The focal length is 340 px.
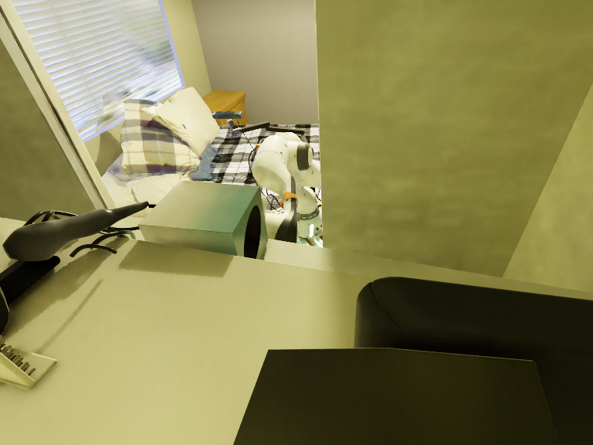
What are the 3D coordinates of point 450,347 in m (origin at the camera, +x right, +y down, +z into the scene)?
(0.077, 0.062, 0.160)

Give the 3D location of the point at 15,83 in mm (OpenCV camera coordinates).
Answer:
(-789, -394, 1053)

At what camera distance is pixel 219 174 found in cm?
260.3

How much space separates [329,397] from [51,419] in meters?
0.268

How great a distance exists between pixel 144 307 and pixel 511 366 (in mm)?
348

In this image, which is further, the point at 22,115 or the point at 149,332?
the point at 22,115

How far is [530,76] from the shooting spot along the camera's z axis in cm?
60.3

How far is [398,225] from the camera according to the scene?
0.921 metres

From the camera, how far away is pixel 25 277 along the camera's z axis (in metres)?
0.409

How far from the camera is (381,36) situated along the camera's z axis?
0.654 meters

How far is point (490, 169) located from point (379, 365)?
0.738 meters

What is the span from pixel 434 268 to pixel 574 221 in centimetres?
30.7

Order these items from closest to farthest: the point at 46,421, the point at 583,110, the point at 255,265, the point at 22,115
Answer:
the point at 46,421
the point at 255,265
the point at 583,110
the point at 22,115

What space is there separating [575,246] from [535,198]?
0.226 metres

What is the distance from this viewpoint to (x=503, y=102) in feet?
2.118

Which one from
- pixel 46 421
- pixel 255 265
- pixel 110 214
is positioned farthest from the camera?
pixel 110 214

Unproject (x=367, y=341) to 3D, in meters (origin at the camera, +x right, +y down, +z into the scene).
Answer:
(0.042, 0.070, 0.196)

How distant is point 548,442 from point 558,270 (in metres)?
0.635

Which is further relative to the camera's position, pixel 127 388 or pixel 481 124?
pixel 481 124

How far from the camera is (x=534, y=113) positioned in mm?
637

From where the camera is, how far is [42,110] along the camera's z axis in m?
1.095

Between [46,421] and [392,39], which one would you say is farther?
[392,39]

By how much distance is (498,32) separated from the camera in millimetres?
582
